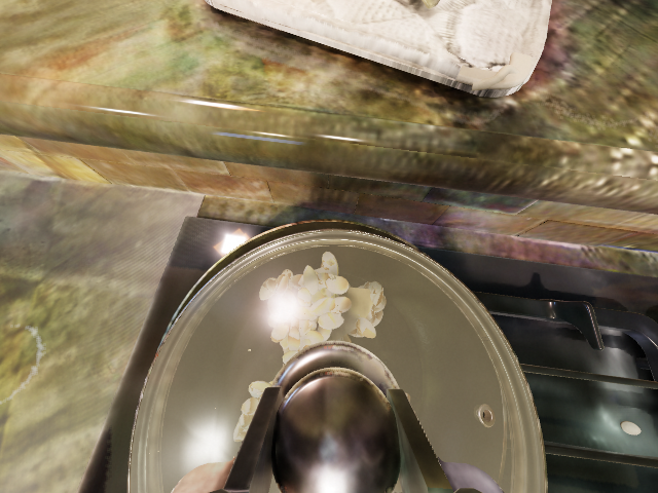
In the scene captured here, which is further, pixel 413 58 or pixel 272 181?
pixel 272 181

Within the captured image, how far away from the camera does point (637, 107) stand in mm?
125

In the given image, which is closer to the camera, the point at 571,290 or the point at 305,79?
the point at 305,79

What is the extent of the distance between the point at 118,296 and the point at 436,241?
1.149ft

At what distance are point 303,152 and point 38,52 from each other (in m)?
0.15

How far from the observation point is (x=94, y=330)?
0.23 metres

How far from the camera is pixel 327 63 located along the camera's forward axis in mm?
129

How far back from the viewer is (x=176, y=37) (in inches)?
5.20

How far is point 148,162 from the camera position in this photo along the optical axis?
9.56 inches

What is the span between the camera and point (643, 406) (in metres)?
0.23

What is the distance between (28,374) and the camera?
214 millimetres

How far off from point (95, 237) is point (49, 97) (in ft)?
0.67

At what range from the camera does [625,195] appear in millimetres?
121

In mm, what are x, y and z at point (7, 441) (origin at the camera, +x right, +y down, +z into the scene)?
(-267, 162, 196)

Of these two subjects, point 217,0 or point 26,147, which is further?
point 26,147

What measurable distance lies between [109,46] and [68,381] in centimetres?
27.2

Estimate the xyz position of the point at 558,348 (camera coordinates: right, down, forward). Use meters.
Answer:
(0.234, 0.104, 0.241)
